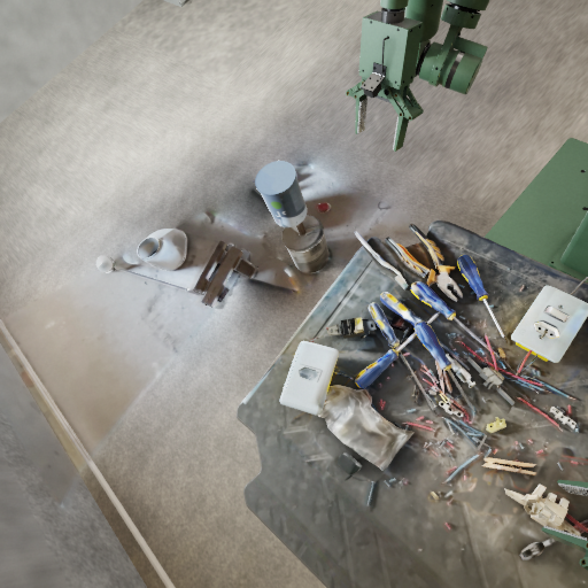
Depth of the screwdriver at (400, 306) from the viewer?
Approx. 0.785 metres
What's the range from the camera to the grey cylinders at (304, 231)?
Approx. 1.567 metres
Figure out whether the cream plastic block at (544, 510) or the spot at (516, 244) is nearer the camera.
The cream plastic block at (544, 510)
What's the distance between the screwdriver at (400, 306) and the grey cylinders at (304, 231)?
Approx. 0.838 metres
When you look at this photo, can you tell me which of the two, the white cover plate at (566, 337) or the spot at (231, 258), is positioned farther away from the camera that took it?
The spot at (231, 258)
